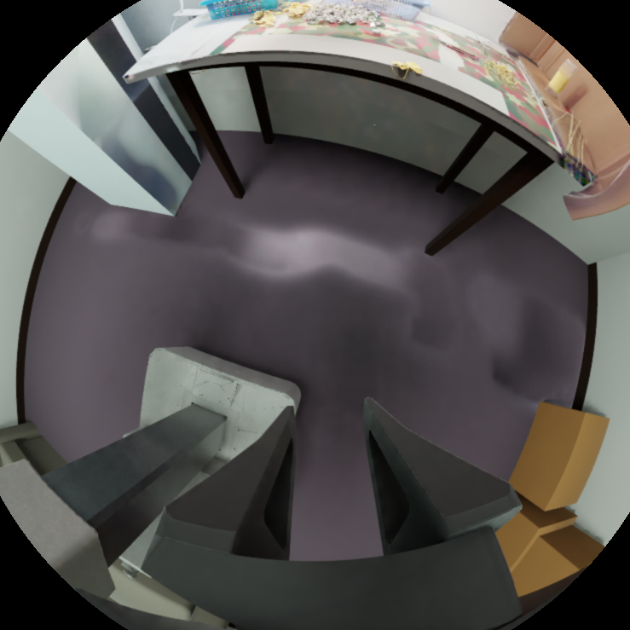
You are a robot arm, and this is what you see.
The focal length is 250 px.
| depth order the pale grey strip near (431,71) vs the surface at (297,322) - farther | The surface at (297,322). |
| the pale grey strip near (431,71) / the surface at (378,60) distance | 3.3 inches. |
| farther of the surface at (369,500) and the surface at (416,58) | The surface at (369,500). |
| the surface at (581,398) depth | 31.8 inches. |
| closer to viewer the surface at (378,60) vs the surface at (465,412) | The surface at (378,60). |
| the surface at (299,437) depth from viewpoint | 35.1 inches. |
| range the surface at (581,398) to the surface at (299,437) | 63.6 inches. |
